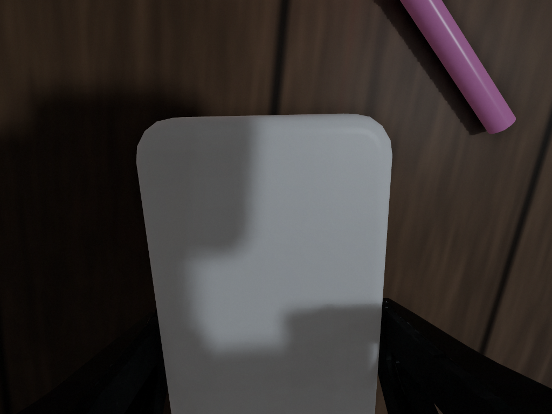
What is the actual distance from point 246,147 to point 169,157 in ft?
0.06

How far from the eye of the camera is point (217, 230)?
0.08m

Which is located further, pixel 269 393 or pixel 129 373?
pixel 269 393

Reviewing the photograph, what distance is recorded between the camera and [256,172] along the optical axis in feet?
0.24

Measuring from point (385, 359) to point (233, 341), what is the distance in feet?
0.13

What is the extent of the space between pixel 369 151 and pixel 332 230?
2.0 cm

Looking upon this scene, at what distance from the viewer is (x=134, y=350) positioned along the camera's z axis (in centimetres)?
7.0

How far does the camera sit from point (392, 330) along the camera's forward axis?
8.0 centimetres

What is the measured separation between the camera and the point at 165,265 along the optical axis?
0.08m

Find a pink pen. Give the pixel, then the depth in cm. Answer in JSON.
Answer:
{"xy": [468, 66], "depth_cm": 9.3}

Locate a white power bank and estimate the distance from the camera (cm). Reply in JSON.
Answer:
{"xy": [280, 260], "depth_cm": 7.9}

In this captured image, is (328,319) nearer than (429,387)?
No

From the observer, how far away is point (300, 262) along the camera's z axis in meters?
0.08

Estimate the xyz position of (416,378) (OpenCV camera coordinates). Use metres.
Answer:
(0.030, 0.036, 0.069)

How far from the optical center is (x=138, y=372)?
0.07 m

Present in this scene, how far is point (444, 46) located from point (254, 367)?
0.10 meters

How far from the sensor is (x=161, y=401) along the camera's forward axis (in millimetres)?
84

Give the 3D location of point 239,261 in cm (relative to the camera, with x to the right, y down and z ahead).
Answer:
(-0.9, 1.3, 7.8)
